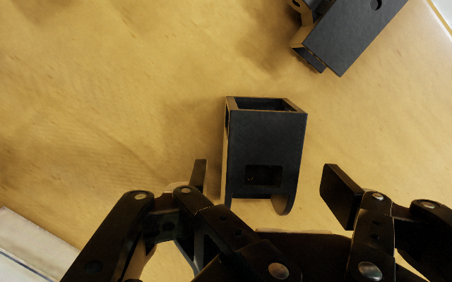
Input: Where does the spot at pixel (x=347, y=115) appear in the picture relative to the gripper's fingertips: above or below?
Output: above
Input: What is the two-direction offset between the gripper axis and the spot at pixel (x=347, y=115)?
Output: 6.7 centimeters to the right and 2.8 centimeters up
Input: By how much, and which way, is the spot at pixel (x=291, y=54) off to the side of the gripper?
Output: 2.2 centimeters to the right
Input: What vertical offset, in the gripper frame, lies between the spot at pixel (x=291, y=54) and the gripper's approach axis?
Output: 7.0 centimeters up
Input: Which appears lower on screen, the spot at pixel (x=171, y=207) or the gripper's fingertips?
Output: the spot at pixel (x=171, y=207)
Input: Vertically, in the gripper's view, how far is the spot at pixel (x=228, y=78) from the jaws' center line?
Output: 5.5 centimeters up
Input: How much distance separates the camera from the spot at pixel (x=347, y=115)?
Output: 19.6 centimeters
